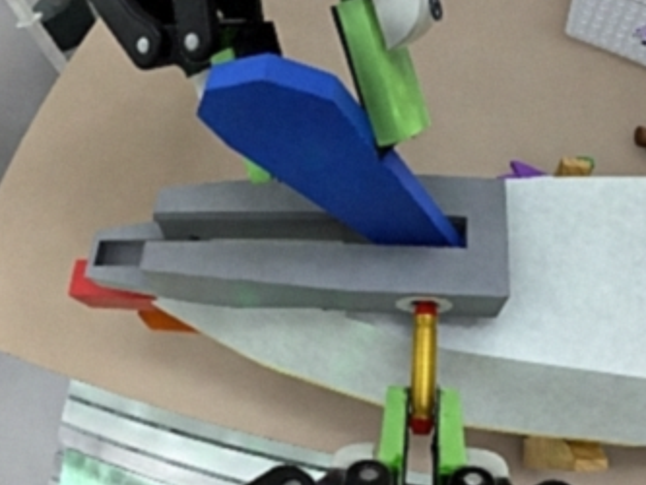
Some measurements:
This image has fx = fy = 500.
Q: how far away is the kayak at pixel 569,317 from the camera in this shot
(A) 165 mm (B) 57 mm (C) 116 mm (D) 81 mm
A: (A) 165 mm
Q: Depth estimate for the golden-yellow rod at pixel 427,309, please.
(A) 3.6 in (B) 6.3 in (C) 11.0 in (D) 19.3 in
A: (B) 6.3 in
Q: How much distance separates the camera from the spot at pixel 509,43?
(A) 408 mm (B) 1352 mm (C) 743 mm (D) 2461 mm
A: (A) 408 mm
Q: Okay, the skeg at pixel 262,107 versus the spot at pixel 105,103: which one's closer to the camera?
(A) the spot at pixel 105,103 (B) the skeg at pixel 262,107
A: (B) the skeg at pixel 262,107
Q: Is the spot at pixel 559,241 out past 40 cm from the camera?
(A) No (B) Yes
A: (A) No
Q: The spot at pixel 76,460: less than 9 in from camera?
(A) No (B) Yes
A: (A) No
